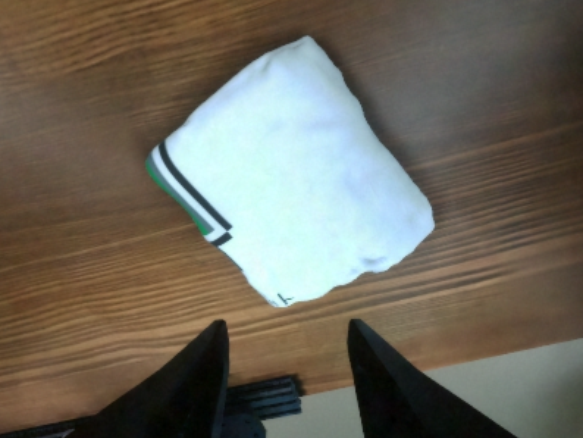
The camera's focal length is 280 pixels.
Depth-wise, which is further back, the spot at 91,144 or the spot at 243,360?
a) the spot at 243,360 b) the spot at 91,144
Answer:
a)
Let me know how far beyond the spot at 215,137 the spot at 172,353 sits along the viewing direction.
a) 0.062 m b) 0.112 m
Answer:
b)
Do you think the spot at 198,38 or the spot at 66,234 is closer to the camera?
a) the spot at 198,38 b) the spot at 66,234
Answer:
a)
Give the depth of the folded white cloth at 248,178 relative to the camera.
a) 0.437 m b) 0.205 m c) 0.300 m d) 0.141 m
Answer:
b)
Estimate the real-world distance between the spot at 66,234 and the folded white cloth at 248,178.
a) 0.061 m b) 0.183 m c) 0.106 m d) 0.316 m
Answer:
b)
